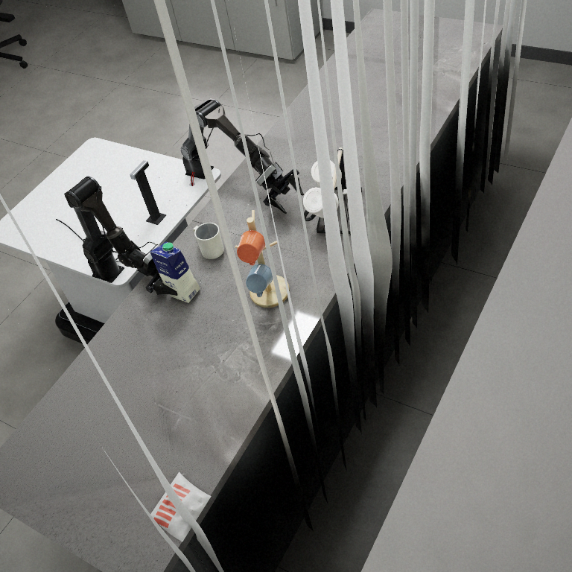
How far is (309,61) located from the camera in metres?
1.52

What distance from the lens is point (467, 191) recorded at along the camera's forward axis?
336.9 cm

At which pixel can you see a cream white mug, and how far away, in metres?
[212, 247], 2.287 metres

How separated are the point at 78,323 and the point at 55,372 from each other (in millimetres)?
249

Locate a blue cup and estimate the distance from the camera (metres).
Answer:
(258, 275), 2.014 metres

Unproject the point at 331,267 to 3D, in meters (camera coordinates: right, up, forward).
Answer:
(0.134, 0.054, 2.048)

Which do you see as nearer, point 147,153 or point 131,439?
point 131,439

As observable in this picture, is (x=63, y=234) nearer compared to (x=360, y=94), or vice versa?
(x=360, y=94)

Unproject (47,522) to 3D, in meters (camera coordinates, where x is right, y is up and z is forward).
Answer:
(-0.615, -0.609, 1.775)

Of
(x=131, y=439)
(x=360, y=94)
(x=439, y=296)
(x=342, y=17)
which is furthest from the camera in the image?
(x=439, y=296)

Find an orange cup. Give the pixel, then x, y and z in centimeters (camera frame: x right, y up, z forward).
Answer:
[247,248], at (-10.6, 10.4, 191.4)

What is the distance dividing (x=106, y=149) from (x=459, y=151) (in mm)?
1504

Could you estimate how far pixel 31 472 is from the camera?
1.88 metres

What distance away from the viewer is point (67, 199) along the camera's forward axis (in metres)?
2.17

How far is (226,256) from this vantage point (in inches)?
91.75

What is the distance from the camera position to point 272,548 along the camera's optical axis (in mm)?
2356

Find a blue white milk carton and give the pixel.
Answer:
(170, 273)

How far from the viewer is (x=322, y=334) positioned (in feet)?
7.17

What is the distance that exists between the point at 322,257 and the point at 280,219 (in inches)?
9.80

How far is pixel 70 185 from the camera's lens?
2885 mm

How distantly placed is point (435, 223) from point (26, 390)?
198.7cm
